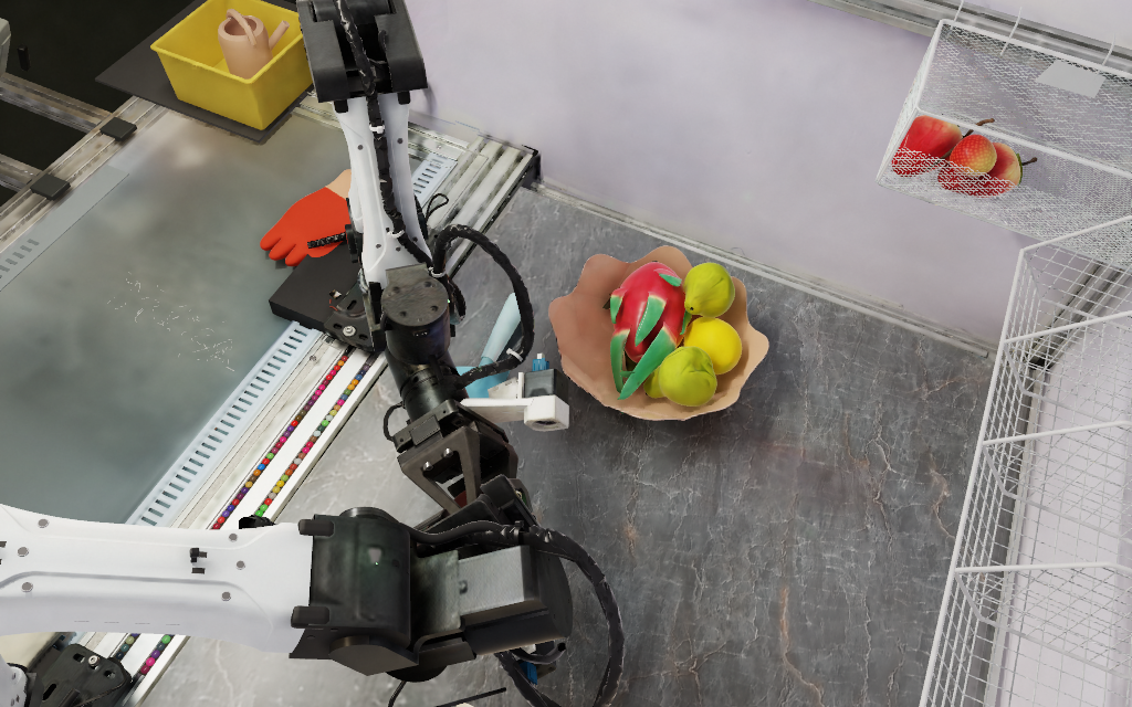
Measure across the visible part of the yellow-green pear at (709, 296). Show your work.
Physical size ≈ 6.5 cm
Edges: (709, 262), (709, 317)
Apparent size = 317 − 262 = 55 px
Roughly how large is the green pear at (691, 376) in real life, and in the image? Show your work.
Physical size ≈ 6.8 cm
Edges: (657, 367), (717, 383)
Apparent size = √((717 − 657)² + (383 − 367)²) = 62 px
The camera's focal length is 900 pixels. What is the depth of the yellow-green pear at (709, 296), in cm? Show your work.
Depth = focal length × physical size ÷ apparent size = 900 × 6.5 ÷ 55 = 106.4 cm
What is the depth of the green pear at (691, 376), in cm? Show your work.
Depth = focal length × physical size ÷ apparent size = 900 × 6.8 ÷ 62 = 98.7 cm
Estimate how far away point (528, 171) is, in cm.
130.5
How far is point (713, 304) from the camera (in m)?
1.03
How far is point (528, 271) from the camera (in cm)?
116.3
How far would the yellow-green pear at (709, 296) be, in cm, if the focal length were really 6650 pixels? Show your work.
Depth = focal length × physical size ÷ apparent size = 6650 × 6.5 ÷ 55 = 785.9 cm
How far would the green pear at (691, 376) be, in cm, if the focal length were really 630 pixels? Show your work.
Depth = focal length × physical size ÷ apparent size = 630 × 6.8 ÷ 62 = 69.1 cm
